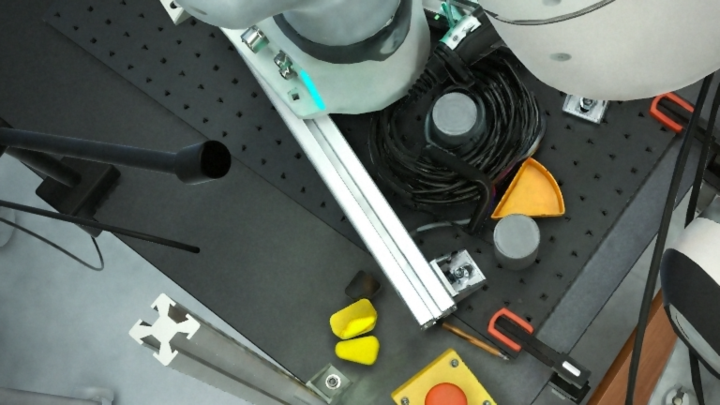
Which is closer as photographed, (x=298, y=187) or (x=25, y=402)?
(x=298, y=187)

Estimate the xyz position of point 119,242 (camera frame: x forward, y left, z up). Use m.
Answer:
(1.966, 0.388, -0.064)

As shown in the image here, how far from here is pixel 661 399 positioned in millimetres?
796

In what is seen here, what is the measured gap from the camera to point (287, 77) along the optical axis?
3.779ft

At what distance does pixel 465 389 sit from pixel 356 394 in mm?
120

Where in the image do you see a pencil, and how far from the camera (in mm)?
(484, 347), 1162 mm

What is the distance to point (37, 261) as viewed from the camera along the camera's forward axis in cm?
197.3

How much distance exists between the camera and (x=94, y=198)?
1219 millimetres

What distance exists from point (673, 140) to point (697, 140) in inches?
0.92

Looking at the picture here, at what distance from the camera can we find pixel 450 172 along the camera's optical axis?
1164 mm

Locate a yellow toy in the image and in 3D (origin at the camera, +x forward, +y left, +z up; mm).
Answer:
(364, 352), at (1166, -4, -143)

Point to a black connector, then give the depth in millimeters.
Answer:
(461, 52), 1122 millimeters

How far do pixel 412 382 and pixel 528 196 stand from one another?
21.6 cm

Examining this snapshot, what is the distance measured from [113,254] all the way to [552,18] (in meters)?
1.524

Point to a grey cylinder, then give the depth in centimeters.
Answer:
[524, 246], 111.3 centimeters

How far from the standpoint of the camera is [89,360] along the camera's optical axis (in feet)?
6.320

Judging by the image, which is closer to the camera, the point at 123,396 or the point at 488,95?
the point at 488,95

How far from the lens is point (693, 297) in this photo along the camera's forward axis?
67.7 cm

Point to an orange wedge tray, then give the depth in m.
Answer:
(530, 197), 1.180 m

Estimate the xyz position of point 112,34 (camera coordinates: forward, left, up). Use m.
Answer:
(1.276, 0.260, 0.176)

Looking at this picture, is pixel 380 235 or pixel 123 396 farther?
pixel 123 396

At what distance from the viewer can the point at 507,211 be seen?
1.179 m
